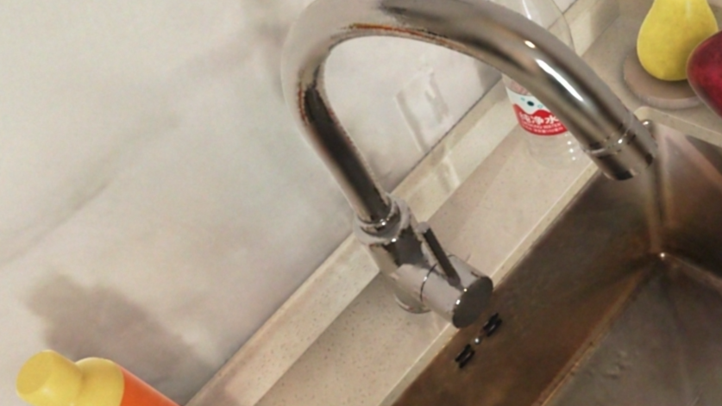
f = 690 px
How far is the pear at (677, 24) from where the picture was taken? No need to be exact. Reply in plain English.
From the viewpoint of this photo, the pear at (677, 24) is 56 cm away.
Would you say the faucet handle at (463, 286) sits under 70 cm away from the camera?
Yep
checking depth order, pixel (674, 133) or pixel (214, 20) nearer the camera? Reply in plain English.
Measured from the camera, the closer of pixel (674, 133) and pixel (214, 20) is pixel (214, 20).
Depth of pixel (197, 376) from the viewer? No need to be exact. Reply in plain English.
From the viewpoint of this photo, pixel (197, 376) is 55 cm away.
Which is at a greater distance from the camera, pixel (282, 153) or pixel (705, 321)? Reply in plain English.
Given pixel (282, 153) and pixel (705, 321), the farther one from the lens is pixel (705, 321).
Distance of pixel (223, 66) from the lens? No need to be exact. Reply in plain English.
The range from the camera to pixel (223, 66) is 43 cm.
